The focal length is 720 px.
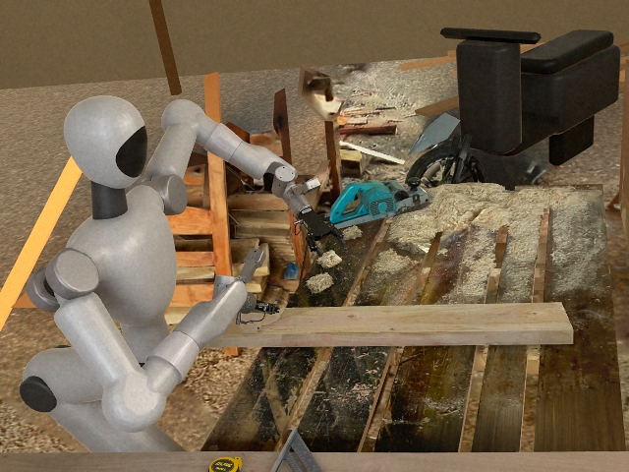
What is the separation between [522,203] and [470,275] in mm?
468

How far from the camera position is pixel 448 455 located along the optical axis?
1.490 meters

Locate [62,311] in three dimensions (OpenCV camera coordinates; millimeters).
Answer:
(-517, 154, 1480)

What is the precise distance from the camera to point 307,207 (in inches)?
81.56

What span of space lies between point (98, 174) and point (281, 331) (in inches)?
26.65

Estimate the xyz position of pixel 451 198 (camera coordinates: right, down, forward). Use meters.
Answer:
(0.482, -0.133, 2.540)

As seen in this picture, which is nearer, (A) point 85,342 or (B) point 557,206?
(A) point 85,342

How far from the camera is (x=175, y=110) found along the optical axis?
2.042 meters

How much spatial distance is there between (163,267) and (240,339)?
0.387 meters

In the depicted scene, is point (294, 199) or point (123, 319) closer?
point (123, 319)

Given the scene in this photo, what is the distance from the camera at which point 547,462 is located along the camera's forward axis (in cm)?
143.6

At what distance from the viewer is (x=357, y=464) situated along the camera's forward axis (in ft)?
4.936

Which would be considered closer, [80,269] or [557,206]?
[80,269]

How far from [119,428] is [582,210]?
1.695m

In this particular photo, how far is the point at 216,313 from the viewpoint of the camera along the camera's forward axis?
162.1cm

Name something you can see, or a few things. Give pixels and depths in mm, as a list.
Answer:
- grey metal speed square [295,442]: 1571 mm
- teal electric planer [379,196]: 2543 mm
- pale wooden plank [371,329]: 1921 mm

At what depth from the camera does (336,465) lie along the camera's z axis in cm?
151.0

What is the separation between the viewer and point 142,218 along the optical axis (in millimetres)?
1677
